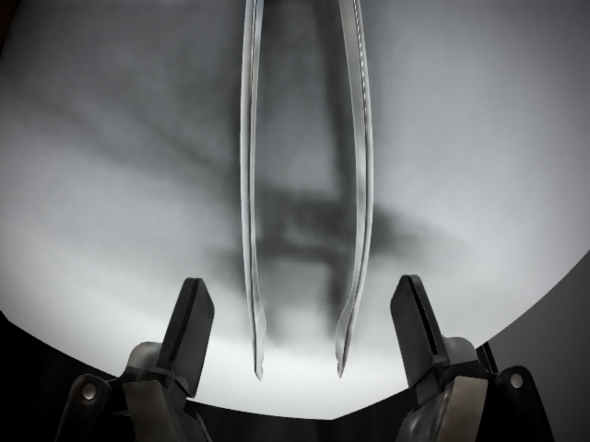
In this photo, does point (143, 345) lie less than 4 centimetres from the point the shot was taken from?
No
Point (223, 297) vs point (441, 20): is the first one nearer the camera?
No
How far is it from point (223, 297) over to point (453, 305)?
15.7 centimetres
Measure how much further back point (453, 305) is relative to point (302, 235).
4.1 centimetres
